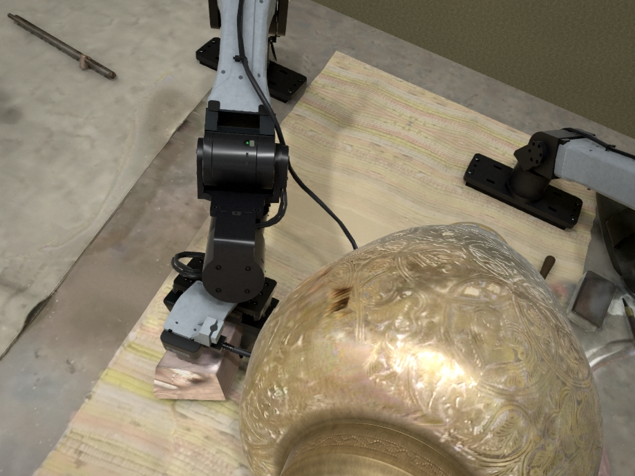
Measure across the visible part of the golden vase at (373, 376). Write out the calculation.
Physical size ≈ 27.2 cm
Endpoints: (245, 376), (593, 376)
Size in the image = 593 - 245 = 348 px
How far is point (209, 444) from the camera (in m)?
0.649
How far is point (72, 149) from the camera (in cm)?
87.2
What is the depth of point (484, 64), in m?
1.161
